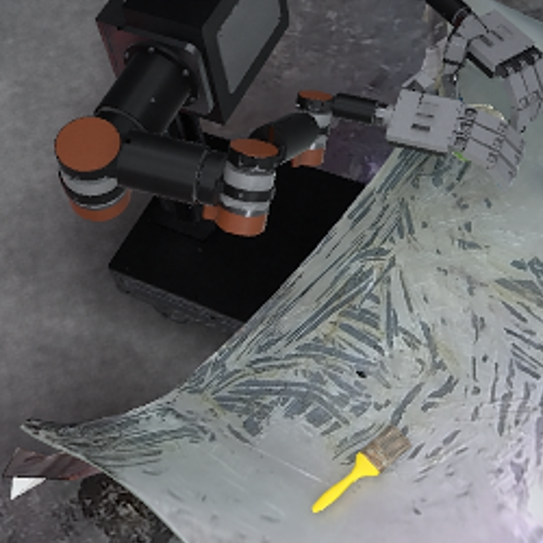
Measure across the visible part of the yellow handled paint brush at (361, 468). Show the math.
Physical span ≈ 20.6 cm
Opposite edges: (312, 510), (402, 434)
Span in the image = √((402 - 312)² + (510 - 434)²) = 118 px
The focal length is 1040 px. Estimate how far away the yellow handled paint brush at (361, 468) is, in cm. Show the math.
Depth = focal length × physical span / span in the image = 1040 × 20.6 / 118 = 181.6 cm
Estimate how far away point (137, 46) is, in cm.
199.5
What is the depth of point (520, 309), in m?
1.901
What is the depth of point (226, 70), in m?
2.074
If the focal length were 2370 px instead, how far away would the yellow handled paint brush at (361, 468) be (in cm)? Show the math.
Depth = focal length × physical span / span in the image = 2370 × 20.6 / 118 = 413.7 cm
